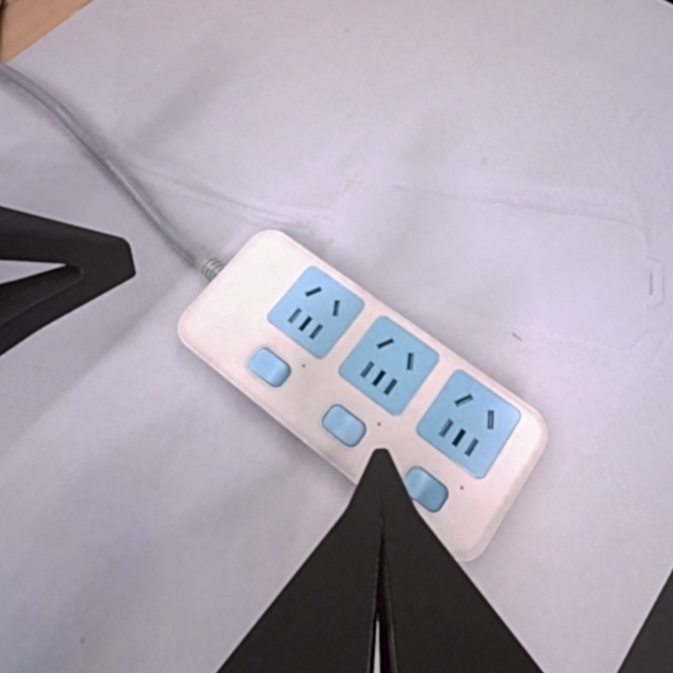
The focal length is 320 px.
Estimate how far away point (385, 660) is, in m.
0.070
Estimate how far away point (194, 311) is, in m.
0.147
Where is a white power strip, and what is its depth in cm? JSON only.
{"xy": [457, 472], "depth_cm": 13.0}
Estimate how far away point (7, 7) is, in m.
0.258
